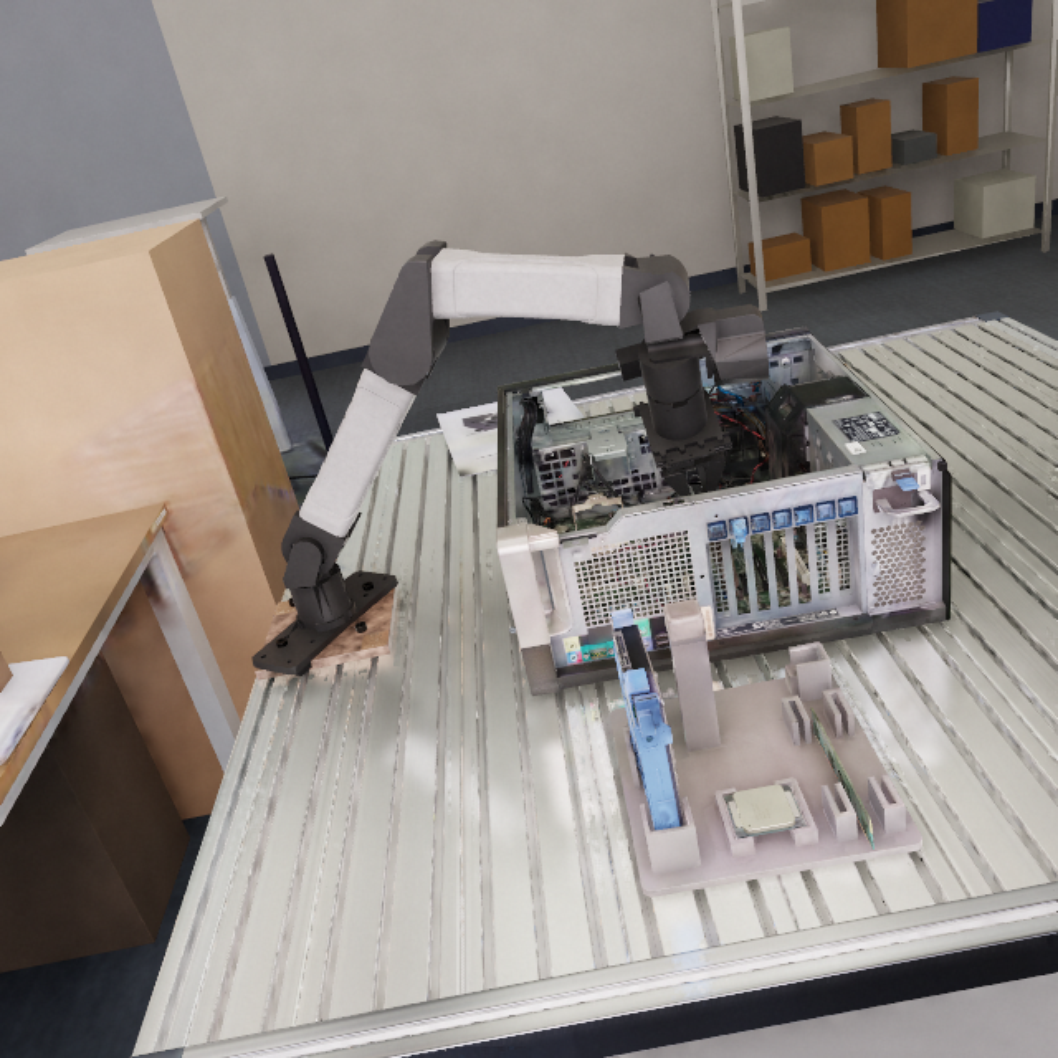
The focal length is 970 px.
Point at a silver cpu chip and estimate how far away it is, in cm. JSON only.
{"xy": [746, 819], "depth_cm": 73.9}
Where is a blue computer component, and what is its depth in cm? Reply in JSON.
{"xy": [660, 772], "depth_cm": 69.8}
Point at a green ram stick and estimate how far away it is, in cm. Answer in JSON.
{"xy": [840, 772], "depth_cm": 75.8}
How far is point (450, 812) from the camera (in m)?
0.844
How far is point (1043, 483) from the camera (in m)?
1.145
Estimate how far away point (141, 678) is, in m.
2.042
